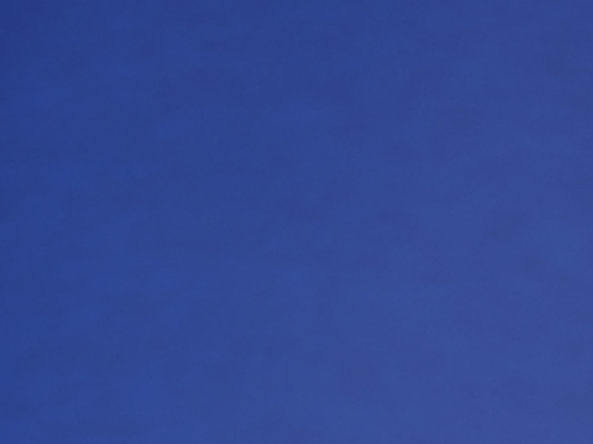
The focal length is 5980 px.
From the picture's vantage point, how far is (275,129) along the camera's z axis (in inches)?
24.71

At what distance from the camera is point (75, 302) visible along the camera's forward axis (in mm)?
604

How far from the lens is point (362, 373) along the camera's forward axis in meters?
0.591

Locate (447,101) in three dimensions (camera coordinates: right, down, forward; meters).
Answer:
(0.016, -0.013, 0.630)

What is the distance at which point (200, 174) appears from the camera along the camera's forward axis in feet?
2.040

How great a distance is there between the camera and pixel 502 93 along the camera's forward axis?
2.068 ft

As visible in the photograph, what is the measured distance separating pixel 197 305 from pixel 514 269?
3.2 cm

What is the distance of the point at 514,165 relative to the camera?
2.031 feet

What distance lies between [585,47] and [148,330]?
0.215ft

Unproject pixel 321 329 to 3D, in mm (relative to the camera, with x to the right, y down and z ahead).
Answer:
(3, 11, 598)

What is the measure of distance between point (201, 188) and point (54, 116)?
0.072ft

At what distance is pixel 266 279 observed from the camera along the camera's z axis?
1.986 feet

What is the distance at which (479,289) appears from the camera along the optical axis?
601 mm

